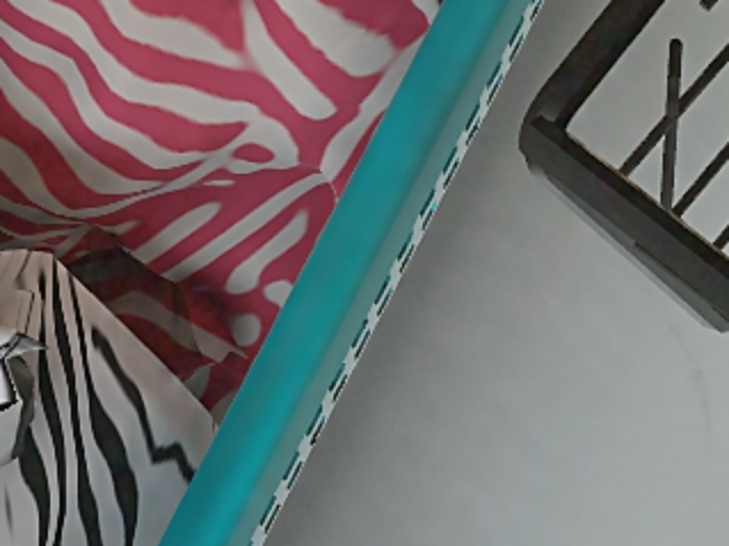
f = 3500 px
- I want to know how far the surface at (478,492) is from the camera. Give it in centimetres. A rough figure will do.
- Roughly 75 centimetres.
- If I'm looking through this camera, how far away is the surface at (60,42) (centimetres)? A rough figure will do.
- Roughly 67 centimetres.
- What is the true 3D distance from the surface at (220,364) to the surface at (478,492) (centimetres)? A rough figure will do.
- Roughly 7 centimetres.
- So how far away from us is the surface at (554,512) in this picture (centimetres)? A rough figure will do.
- Roughly 75 centimetres.
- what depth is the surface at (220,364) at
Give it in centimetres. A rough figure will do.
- Roughly 72 centimetres.
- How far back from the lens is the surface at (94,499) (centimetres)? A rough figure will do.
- Roughly 68 centimetres.
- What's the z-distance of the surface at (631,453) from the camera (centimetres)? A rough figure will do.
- Roughly 75 centimetres.
